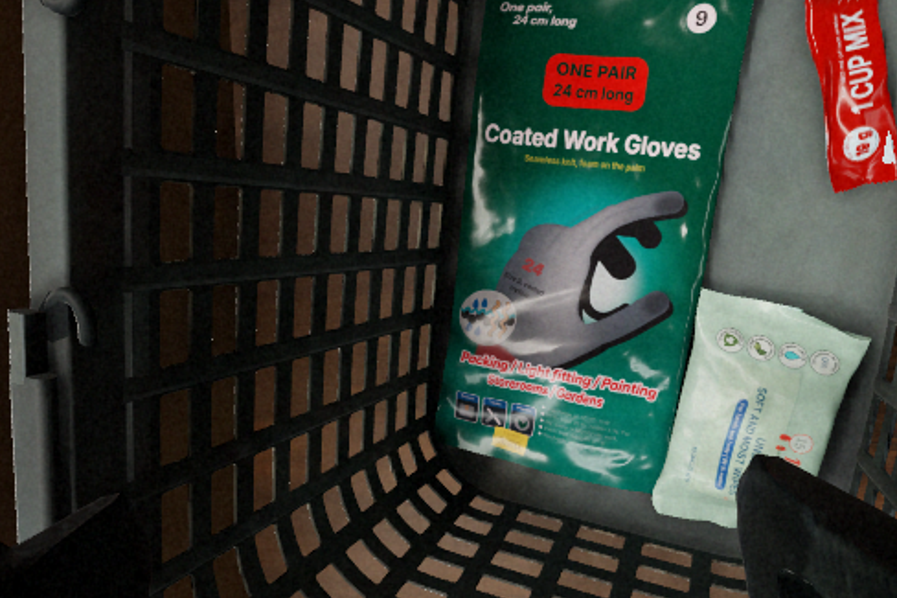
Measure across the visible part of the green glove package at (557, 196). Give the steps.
True size ≈ 13.4 cm
Endpoints: (465, 180), (712, 225)
Size in pixels = √((712 - 465)² + (225 - 180)²) = 251 px
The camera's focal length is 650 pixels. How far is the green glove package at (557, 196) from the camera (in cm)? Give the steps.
Depth = focal length × true size / size in pixels = 650 × 13.4 / 251 = 34.7 cm
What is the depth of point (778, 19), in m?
0.32
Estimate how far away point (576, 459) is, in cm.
37.2
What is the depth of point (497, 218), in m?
0.37
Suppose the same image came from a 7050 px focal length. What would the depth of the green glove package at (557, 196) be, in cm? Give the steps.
Depth = focal length × true size / size in pixels = 7050 × 13.4 / 251 = 376.4 cm
